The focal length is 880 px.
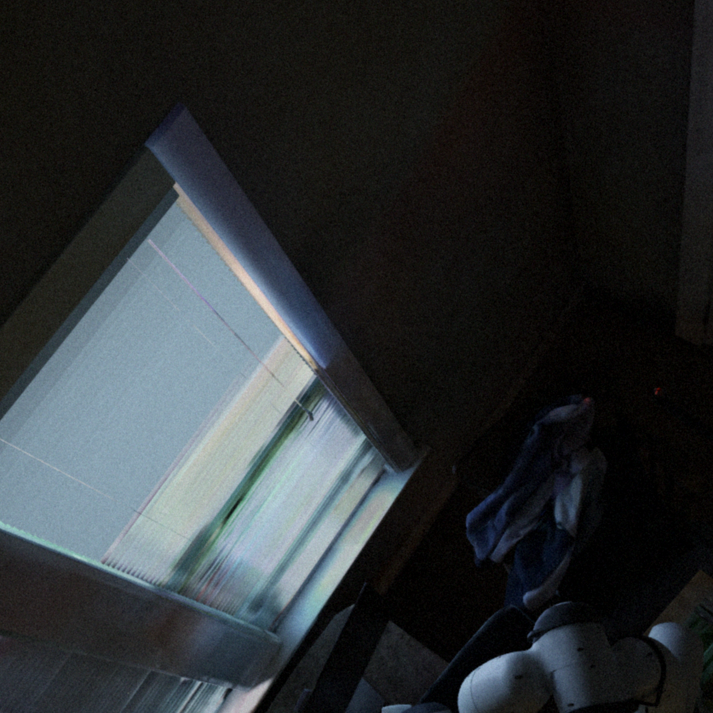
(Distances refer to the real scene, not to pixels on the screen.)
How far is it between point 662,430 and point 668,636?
4.793ft

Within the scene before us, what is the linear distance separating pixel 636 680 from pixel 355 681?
102.1 centimetres

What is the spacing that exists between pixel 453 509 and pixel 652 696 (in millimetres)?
1677

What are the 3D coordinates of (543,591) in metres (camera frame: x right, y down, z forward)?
(0.467, 0.587, 2.190)

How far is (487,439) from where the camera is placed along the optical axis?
2233mm

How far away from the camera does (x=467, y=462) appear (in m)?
2.218

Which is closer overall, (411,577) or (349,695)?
(349,695)

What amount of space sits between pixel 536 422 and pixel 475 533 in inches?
13.84

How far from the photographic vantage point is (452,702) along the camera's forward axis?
6.378ft

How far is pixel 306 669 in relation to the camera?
8.030 ft

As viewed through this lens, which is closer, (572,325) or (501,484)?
(501,484)

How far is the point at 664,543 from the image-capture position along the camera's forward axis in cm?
233.9

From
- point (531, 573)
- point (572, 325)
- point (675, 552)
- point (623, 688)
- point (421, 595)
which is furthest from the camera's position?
point (572, 325)

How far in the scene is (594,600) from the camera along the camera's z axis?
7.714ft

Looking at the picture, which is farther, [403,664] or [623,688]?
[403,664]

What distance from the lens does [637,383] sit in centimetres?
308.8

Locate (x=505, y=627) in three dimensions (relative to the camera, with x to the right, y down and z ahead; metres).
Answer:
(0.340, 0.618, 1.999)

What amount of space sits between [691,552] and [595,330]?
1.049 m

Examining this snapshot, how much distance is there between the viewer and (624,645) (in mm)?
1425

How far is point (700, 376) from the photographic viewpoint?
3.036 meters

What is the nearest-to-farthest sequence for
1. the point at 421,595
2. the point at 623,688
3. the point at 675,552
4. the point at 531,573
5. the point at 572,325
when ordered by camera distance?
the point at 623,688 → the point at 531,573 → the point at 675,552 → the point at 421,595 → the point at 572,325

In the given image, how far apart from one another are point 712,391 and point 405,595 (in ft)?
4.128

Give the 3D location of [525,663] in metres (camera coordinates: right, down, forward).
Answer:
(0.270, 0.492, 1.406)
